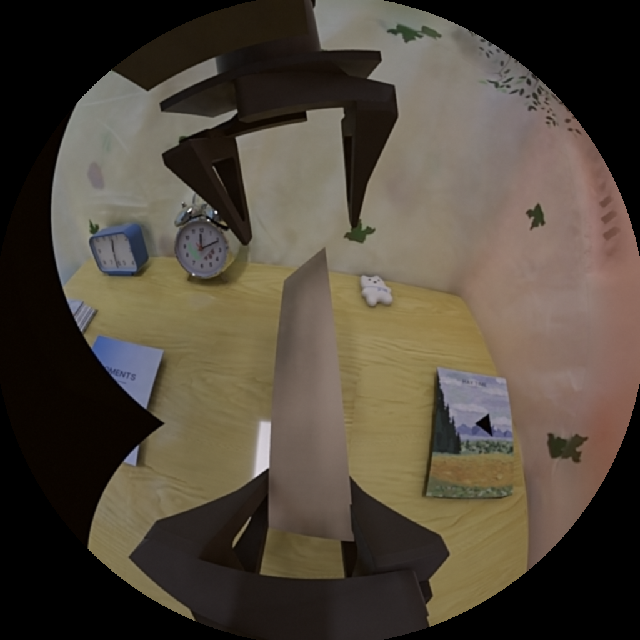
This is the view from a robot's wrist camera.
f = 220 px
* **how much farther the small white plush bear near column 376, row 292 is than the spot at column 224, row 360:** 11 cm
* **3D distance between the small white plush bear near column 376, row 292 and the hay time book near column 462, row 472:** 30 cm
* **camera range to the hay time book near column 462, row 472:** 17 cm
